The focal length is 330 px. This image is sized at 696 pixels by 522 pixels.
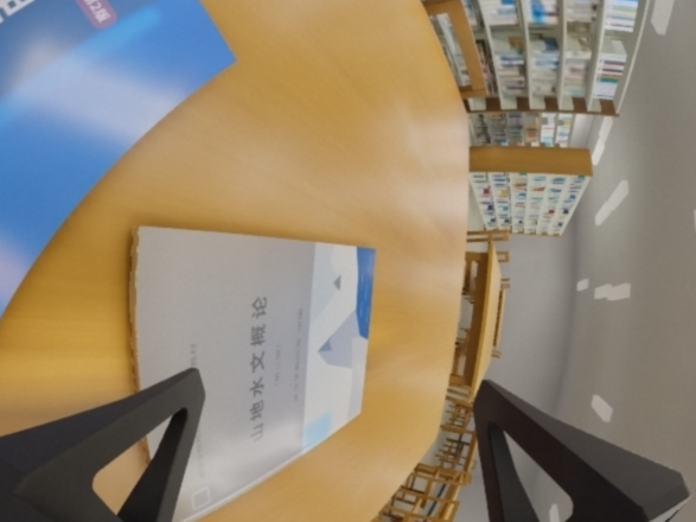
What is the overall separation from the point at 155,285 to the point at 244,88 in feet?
0.46

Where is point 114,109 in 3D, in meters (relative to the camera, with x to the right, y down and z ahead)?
(-0.101, -0.068, 0.107)

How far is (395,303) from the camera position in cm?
45.6

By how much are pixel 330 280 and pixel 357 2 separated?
342 mm

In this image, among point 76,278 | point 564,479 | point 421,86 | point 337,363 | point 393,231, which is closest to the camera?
point 564,479

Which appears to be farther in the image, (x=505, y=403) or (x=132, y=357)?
(x=132, y=357)

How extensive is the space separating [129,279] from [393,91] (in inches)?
16.23

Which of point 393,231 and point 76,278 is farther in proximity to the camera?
point 393,231

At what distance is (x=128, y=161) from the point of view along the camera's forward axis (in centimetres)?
13.1

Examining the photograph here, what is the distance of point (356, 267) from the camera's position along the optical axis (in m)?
0.33

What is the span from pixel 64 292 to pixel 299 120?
0.684 feet

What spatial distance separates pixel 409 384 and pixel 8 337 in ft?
1.90

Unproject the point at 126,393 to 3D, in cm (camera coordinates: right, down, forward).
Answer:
(-11.4, 6.8, 13.2)

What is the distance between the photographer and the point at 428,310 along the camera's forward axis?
62.5cm

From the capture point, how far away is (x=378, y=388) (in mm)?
429

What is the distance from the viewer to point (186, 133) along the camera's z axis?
0.16 meters

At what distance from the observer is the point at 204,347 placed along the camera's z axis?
17.0 cm

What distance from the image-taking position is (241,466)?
0.19m

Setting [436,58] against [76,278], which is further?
[436,58]

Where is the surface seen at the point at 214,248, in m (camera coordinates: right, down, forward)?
(-0.075, -0.007, 0.173)

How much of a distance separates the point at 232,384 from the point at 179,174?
0.433ft

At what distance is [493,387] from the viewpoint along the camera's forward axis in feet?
0.30

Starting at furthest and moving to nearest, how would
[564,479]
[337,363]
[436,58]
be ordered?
[436,58] → [337,363] → [564,479]
